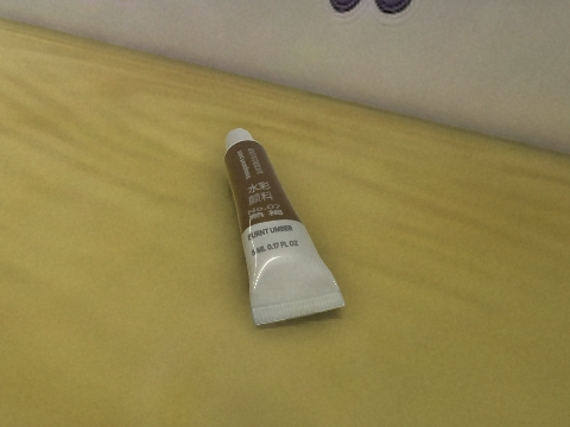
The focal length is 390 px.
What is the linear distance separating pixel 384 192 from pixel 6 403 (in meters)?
0.104

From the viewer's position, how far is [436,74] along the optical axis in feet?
0.537

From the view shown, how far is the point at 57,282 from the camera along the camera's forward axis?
0.076m

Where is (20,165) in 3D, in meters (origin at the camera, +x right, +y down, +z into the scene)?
(-0.076, -0.014, 0.106)

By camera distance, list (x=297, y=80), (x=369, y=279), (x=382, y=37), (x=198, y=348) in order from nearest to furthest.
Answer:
(x=198, y=348)
(x=369, y=279)
(x=382, y=37)
(x=297, y=80)

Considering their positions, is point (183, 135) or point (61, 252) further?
point (183, 135)

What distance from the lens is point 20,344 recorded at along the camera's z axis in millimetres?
65

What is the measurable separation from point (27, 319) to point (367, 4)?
6.30 inches

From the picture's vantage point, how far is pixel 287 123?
0.497 feet

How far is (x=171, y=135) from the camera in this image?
0.132 m

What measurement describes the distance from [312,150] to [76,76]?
0.364ft

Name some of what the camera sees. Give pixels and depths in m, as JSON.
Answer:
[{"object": "brown paint tube", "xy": [295, 267], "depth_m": 0.079}]

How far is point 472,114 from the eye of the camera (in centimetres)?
16.7

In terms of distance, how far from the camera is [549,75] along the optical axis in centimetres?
15.2

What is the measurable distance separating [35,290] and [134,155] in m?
0.056

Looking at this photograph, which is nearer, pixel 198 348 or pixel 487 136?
pixel 198 348

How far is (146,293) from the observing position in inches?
3.06

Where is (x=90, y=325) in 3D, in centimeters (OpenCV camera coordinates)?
(-3.6, 2.1, 7.0)
